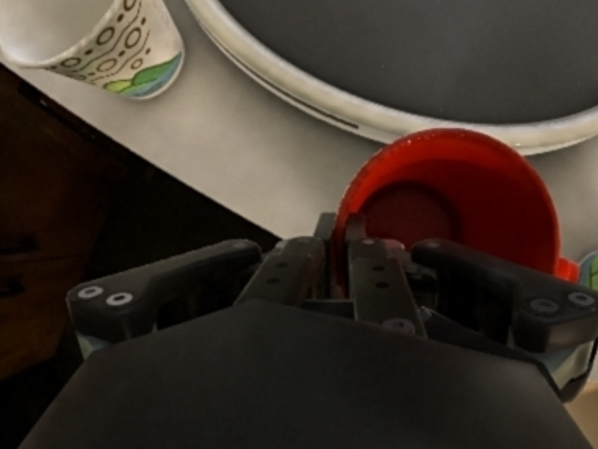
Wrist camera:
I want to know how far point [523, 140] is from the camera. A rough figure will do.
0.21 metres
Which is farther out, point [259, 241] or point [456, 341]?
Point [259, 241]
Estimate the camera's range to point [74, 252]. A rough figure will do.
0.98 metres
